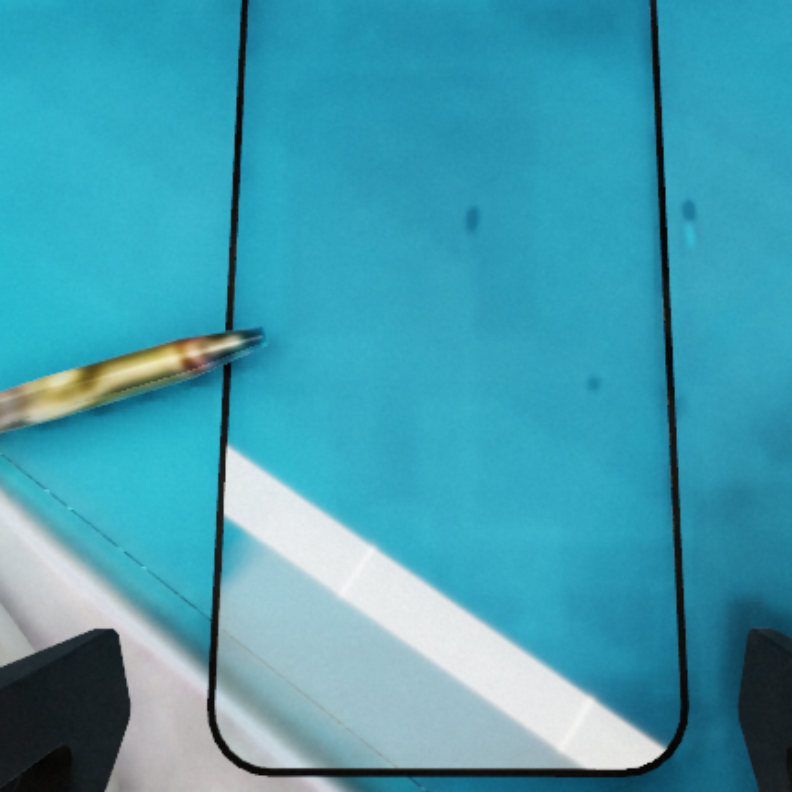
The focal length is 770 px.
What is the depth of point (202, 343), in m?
0.12
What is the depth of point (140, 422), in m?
0.12
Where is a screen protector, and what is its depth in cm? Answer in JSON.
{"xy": [358, 598], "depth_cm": 11.6}
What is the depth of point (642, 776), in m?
0.11
